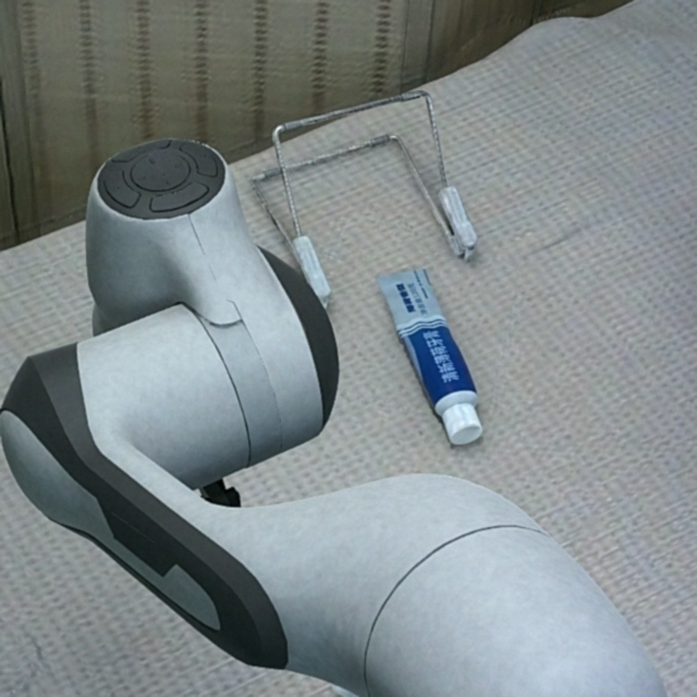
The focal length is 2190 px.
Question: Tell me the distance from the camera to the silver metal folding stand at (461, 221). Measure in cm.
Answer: 194.8

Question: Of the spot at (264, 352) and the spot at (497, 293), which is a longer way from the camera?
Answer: spot at (497, 293)

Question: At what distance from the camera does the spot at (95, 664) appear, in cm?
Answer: 171.0

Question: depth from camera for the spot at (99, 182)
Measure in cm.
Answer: 116.7

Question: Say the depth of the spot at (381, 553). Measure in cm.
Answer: 95.9

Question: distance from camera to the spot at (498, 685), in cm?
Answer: 89.0

